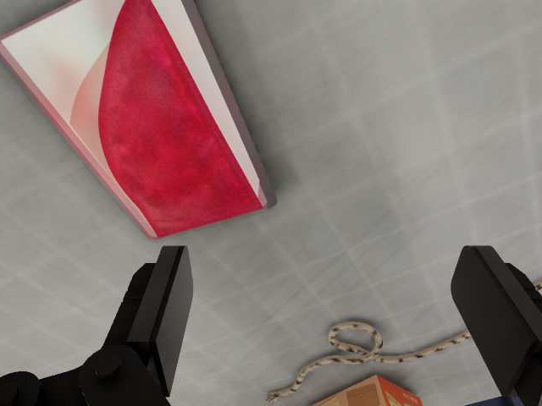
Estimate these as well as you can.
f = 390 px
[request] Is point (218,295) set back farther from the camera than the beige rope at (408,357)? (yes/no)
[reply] No.
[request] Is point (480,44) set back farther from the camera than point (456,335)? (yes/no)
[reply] No.
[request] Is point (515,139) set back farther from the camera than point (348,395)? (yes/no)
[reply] No.
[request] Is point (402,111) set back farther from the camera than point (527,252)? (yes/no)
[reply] No.
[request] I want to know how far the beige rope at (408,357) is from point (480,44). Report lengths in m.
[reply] Approx. 0.287 m.
